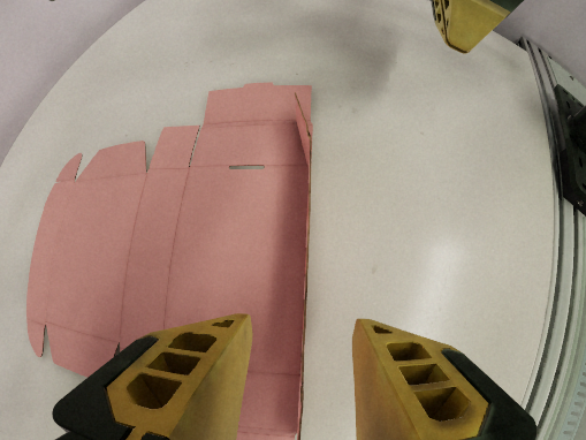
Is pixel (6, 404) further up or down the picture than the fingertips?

Down.

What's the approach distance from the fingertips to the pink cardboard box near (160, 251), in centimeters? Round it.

Roughly 9 cm.

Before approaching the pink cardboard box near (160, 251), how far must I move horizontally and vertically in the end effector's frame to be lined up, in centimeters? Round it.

11 cm left and 2 cm down.

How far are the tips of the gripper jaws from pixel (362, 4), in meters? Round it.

Roughly 0.44 m.

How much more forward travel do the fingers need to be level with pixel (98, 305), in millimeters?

Roughly 53 mm.

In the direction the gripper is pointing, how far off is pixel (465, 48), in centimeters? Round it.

Roughly 9 cm.

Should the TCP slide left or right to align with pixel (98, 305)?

Left.

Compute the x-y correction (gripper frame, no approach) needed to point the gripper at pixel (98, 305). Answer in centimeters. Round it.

16 cm left and 5 cm down.

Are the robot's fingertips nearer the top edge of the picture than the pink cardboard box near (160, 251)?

No.

